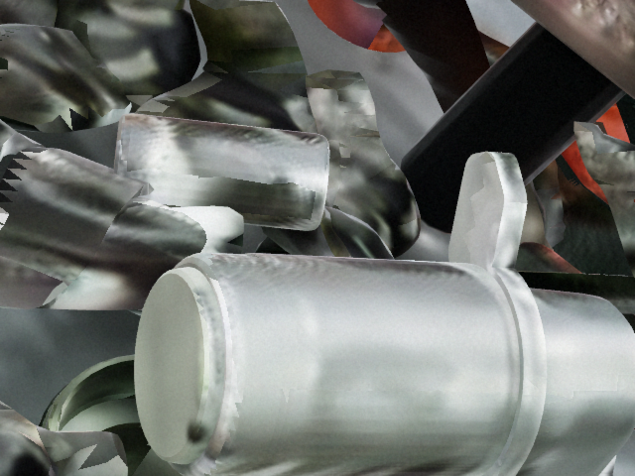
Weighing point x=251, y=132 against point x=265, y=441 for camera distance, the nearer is point x=265, y=441.
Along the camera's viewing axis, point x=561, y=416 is 25 inches out.
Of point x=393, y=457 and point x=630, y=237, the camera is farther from point x=630, y=237.
